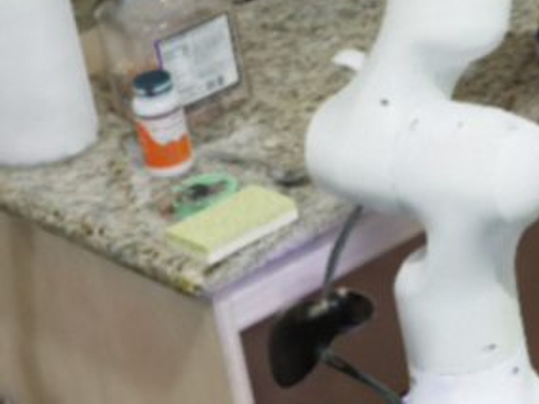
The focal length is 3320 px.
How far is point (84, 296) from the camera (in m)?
3.503
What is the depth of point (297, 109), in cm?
356.4
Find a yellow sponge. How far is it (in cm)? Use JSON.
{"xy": [255, 209], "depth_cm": 330.6}
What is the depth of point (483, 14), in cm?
294.8
